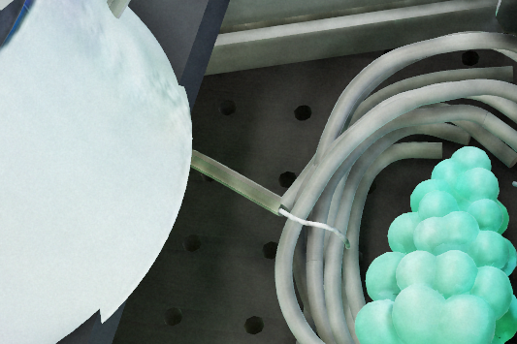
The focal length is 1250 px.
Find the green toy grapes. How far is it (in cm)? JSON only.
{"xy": [441, 296], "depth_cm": 32.6}
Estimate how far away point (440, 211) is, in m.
0.34
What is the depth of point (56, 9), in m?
0.28
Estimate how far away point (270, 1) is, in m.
0.39
